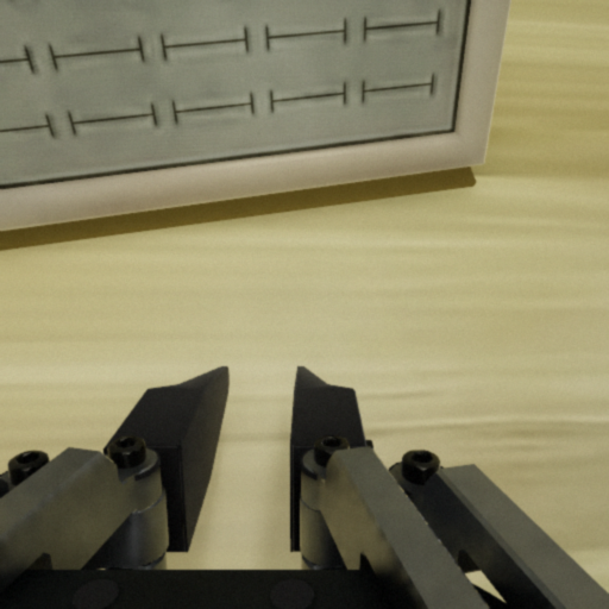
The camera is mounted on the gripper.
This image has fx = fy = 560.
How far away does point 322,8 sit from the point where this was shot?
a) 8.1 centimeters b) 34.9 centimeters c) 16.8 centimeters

c)

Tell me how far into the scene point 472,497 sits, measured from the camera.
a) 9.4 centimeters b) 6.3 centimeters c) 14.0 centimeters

b)

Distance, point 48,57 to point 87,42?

1.2 centimeters

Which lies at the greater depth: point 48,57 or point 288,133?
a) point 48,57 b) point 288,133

b)

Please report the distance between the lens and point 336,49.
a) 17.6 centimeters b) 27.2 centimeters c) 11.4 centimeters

a)

